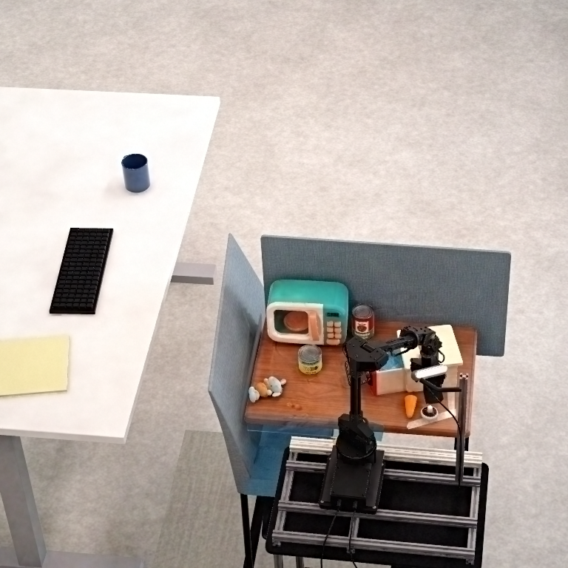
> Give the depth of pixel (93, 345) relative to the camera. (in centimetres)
434
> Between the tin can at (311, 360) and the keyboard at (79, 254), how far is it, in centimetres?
80
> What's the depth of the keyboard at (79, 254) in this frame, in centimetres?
459
